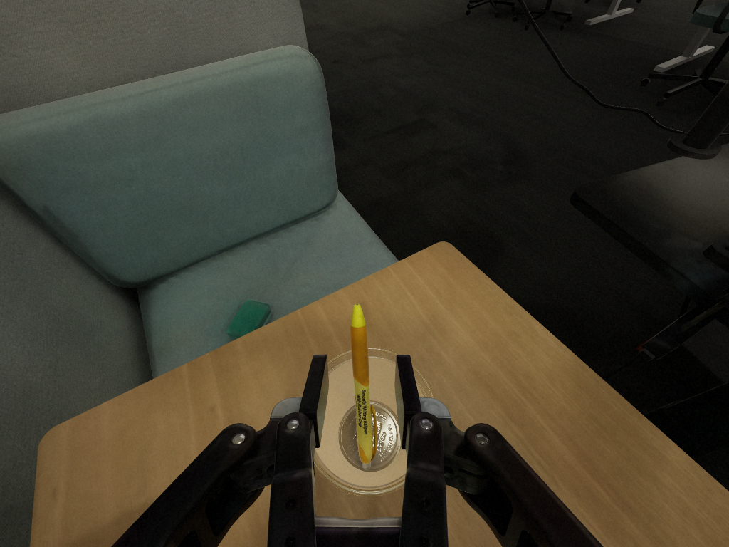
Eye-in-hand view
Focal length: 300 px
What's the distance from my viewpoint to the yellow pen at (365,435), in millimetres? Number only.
231

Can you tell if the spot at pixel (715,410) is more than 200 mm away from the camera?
Yes.

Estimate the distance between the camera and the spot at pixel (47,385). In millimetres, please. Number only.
420

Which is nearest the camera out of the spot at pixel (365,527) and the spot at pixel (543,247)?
spot at pixel (365,527)

